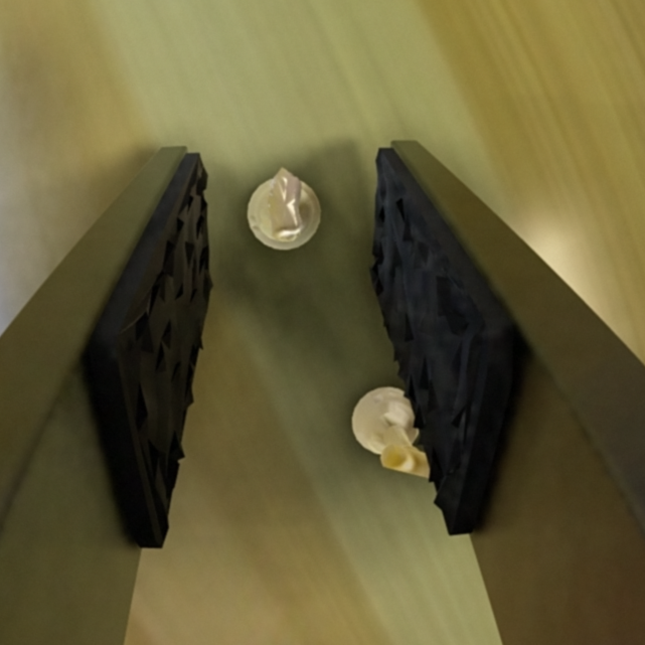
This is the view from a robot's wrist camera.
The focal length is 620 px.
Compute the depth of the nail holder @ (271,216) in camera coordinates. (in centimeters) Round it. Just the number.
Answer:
8
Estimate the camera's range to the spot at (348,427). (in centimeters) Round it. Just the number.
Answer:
11
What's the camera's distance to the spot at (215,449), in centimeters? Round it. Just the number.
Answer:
11
